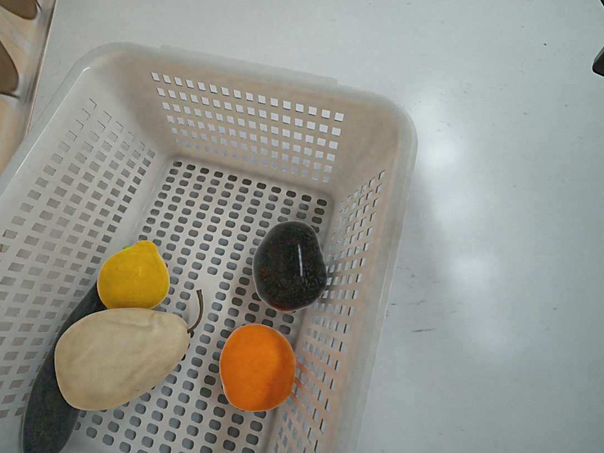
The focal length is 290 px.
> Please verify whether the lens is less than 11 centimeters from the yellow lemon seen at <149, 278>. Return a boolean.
False
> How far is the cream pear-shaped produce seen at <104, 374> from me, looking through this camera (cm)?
18 centimeters
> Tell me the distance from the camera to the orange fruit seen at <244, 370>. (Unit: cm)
20 centimeters
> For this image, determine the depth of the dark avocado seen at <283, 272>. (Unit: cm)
21 centimeters
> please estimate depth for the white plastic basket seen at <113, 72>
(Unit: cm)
22 centimeters
